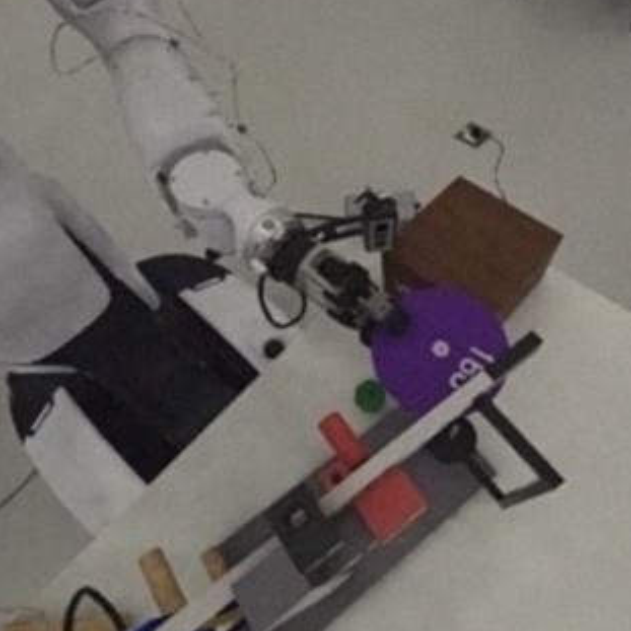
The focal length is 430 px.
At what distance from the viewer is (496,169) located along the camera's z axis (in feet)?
5.273

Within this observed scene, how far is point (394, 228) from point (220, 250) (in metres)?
0.206

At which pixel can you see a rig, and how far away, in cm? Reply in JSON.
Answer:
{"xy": [443, 457], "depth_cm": 43.1}

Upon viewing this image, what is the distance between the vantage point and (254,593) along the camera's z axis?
239 millimetres

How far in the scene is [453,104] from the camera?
6.073 feet

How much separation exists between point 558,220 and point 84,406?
1560 millimetres

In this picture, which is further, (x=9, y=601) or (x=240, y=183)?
(x=9, y=601)

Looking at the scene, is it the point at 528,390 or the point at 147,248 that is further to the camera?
the point at 147,248

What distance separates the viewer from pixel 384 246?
0.509 metres

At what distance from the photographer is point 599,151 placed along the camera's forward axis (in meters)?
1.560

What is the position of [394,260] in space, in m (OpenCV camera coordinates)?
(0.115, -0.074, 0.539)

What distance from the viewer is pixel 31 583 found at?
122.4 cm

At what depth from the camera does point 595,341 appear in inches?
20.82

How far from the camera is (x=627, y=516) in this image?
0.426 meters

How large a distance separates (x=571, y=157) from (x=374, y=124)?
841 millimetres

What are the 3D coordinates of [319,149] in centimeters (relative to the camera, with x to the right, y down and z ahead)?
(6.6, -71.9, 185.6)

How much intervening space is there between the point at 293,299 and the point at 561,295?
101.4 centimetres

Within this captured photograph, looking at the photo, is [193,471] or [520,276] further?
[193,471]
